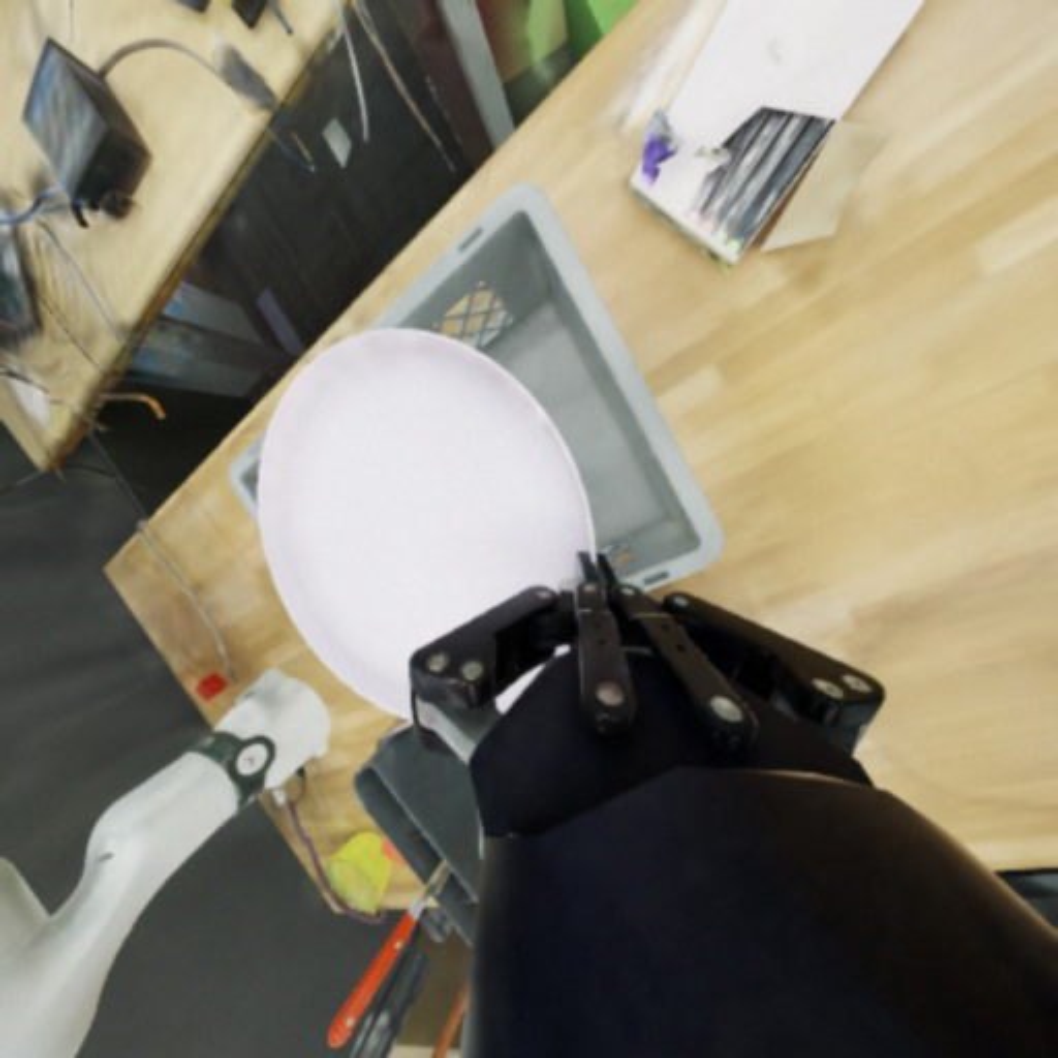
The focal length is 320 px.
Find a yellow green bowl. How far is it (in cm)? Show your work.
Position in the image: (364, 866)
Edge pixels: (335, 855), (386, 881)
Span in pixels = sqrt((386 - 335)**2 + (881 - 855)**2) = 57 px
Actual span ~ 10.3 cm
Distance from the camera = focal length * actual span / span in pixels = 320 * 10.3 / 57 = 57.8 cm
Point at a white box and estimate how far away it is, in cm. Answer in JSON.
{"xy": [736, 187], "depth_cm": 26.2}
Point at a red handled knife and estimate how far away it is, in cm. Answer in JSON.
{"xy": [368, 980], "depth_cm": 29.9}
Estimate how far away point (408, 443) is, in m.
0.199
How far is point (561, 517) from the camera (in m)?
0.175
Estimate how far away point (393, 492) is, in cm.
21.0
